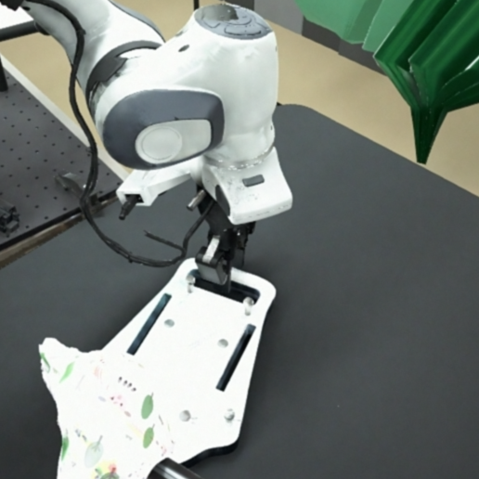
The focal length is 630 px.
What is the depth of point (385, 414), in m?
0.679
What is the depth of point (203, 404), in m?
0.668
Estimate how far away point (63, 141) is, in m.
1.032
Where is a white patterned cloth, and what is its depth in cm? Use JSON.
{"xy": [113, 471], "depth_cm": 39.9}
